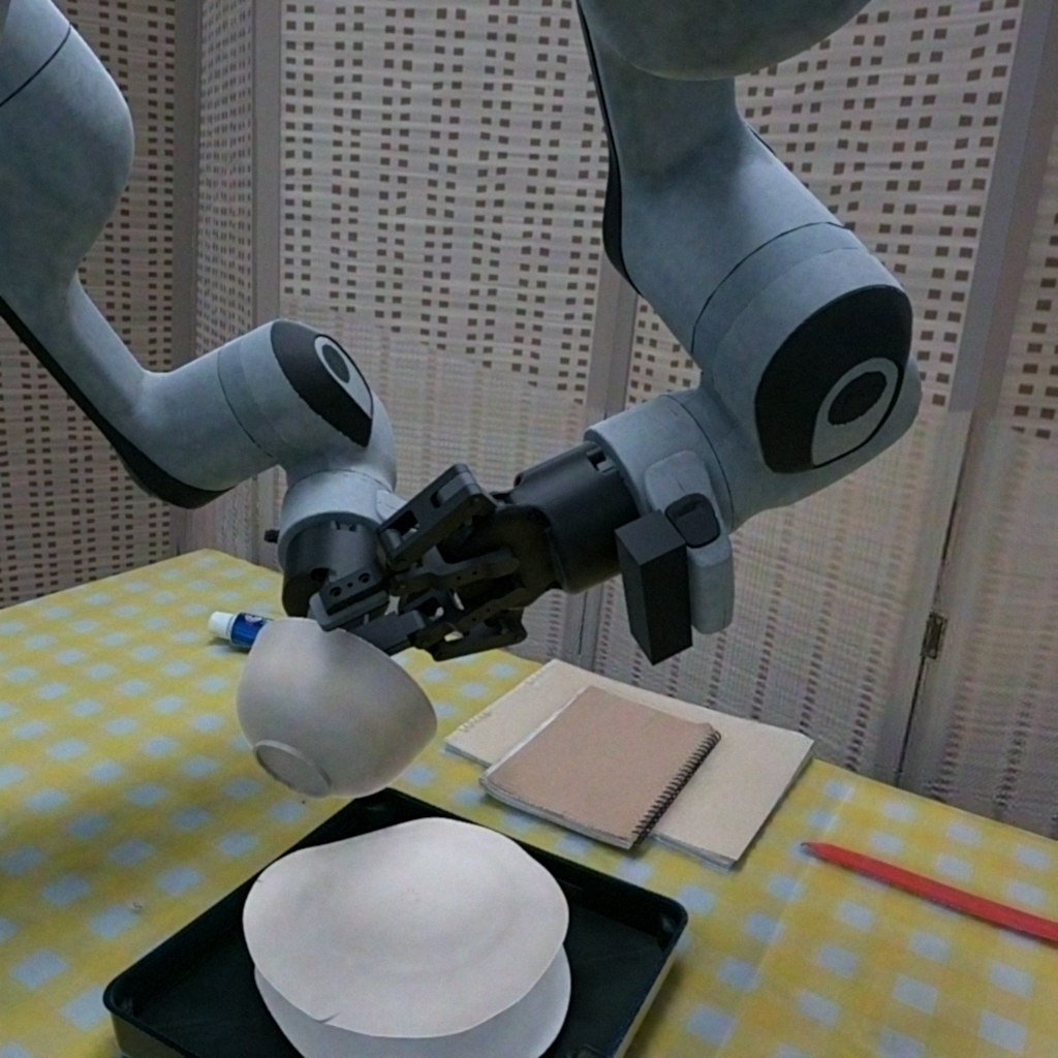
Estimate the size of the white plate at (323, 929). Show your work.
Actual size ≈ 19.9 cm
Edge pixels: (260, 972), (562, 893)
Size in pixels = sqrt((562 - 260)^2 + (972 - 893)^2) = 312 px
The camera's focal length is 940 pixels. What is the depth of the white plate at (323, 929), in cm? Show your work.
Distance from the camera = focal length * actual size / size in pixels = 940 * 19.9 / 312 = 60.0 cm
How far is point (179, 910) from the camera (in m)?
0.68
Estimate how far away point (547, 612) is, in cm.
136.8
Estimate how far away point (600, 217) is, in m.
1.20
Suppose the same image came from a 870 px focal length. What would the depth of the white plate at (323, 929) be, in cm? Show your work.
Distance from the camera = focal length * actual size / size in pixels = 870 * 19.9 / 312 = 55.5 cm
